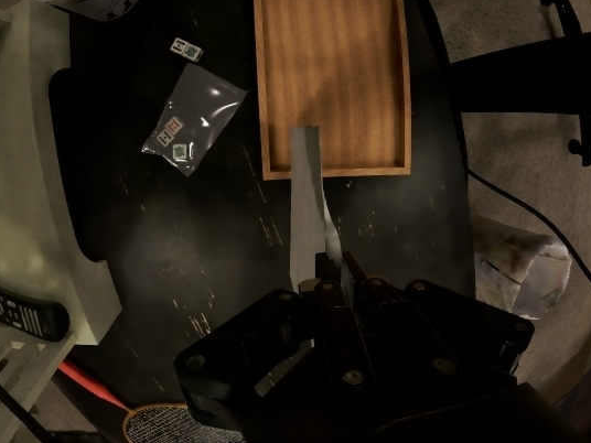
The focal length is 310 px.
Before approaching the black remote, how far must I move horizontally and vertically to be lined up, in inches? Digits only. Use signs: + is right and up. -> [-13.9, -4.4]
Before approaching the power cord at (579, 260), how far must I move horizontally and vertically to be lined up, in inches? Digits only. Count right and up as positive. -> [13.2, -1.6]
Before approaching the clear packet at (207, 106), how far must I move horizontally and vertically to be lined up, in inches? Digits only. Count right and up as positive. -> [-4.0, 4.0]
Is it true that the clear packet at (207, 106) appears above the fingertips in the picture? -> yes
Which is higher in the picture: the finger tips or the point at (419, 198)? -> the point at (419, 198)
